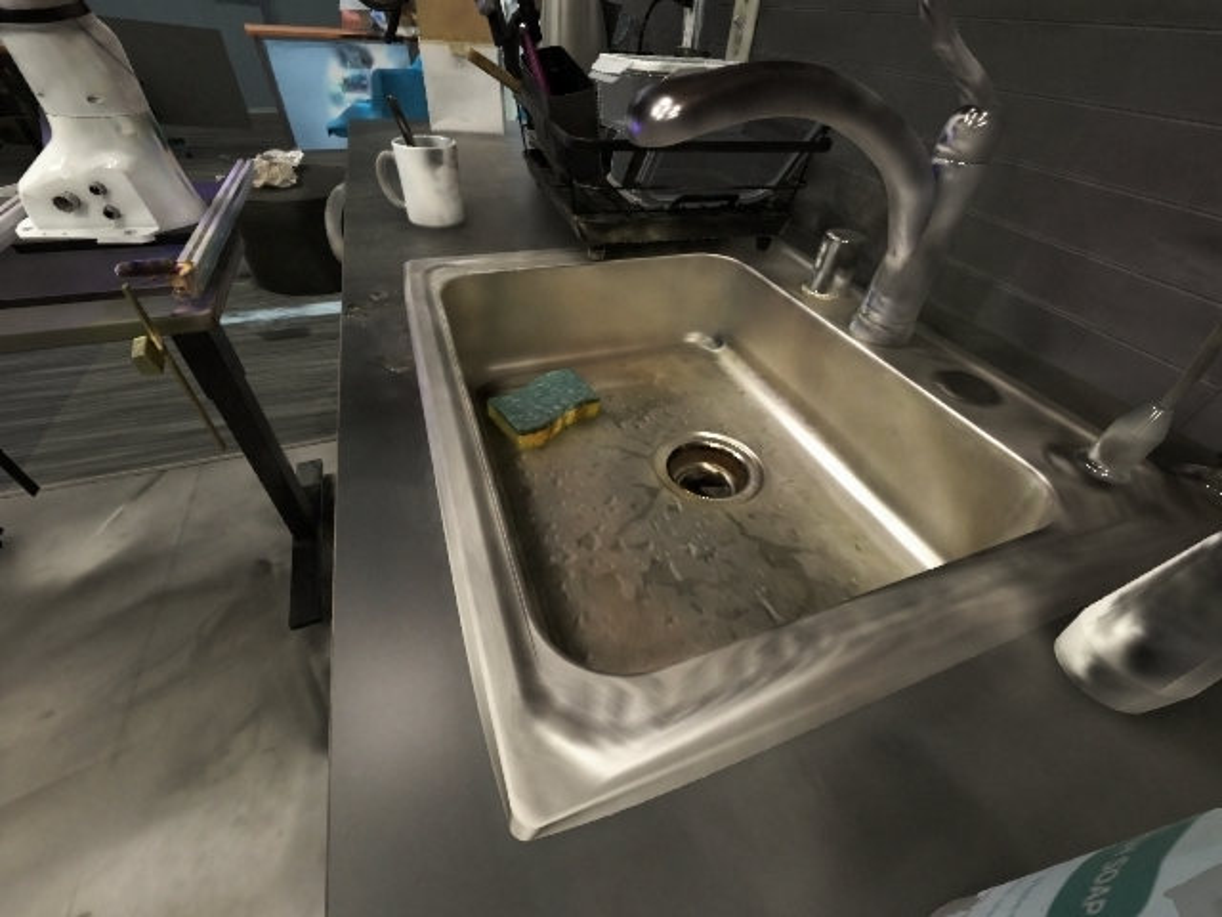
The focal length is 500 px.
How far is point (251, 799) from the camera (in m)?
0.890
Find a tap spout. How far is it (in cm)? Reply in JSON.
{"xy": [797, 81], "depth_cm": 31.5}
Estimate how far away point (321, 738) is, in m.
0.968
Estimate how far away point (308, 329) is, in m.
2.105
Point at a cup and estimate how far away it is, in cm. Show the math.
Location: (426, 180)
Edge pixels: (381, 187), (459, 178)
Size in pixels = √((459 - 381)² + (187 - 178)²) = 79 px
Physical size ≈ 10.2 cm
Distance from the camera = focal length · physical size / size in pixels = 500 · 10.2 / 79 = 64.6 cm
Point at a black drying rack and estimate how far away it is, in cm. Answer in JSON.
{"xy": [646, 222], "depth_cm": 54.5}
